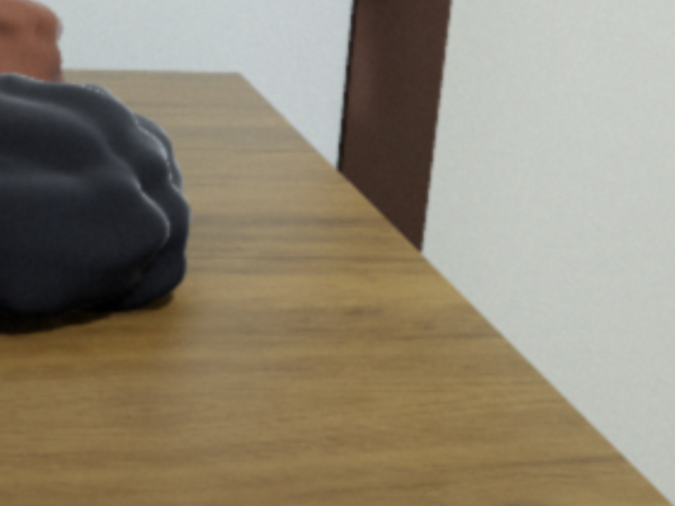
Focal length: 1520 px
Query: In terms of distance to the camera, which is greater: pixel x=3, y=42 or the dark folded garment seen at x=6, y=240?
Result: pixel x=3, y=42
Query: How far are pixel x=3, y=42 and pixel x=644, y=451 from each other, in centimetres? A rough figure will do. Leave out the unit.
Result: 89
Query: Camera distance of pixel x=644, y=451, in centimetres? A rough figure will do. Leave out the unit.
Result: 158
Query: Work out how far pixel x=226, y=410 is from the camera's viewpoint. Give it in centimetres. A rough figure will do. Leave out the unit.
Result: 64
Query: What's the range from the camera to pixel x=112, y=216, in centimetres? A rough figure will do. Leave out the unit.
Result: 72
